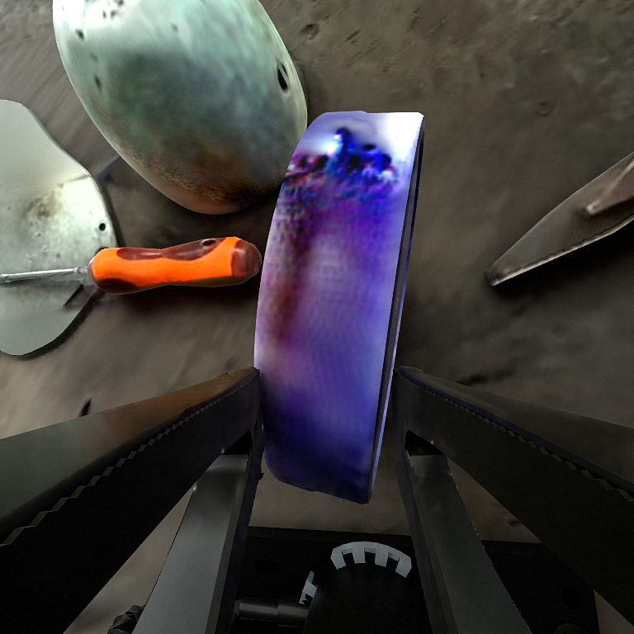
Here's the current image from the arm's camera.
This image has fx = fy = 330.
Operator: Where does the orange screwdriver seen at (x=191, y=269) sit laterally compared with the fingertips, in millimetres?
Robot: 74 millimetres left
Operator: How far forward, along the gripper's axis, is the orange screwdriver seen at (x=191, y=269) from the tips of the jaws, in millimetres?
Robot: 126 millimetres
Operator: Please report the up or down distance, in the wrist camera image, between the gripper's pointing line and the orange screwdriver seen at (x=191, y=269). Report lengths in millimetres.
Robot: 2 millimetres up
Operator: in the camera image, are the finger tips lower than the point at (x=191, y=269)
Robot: yes
